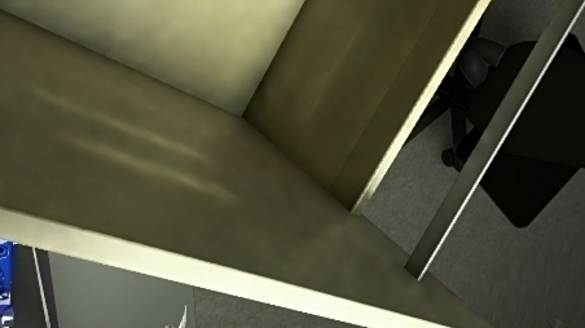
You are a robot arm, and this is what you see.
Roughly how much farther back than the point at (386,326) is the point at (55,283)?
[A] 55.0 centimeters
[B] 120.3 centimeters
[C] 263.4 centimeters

[A] 55.0 centimeters

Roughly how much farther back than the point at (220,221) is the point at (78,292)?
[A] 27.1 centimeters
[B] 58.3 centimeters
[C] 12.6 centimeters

[B] 58.3 centimeters

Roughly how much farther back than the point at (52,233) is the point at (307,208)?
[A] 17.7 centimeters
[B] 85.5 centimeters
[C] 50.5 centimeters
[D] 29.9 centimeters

[A] 17.7 centimeters

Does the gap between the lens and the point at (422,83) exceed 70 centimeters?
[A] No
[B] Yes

[A] No

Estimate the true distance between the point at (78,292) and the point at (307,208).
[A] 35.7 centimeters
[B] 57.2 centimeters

[B] 57.2 centimeters

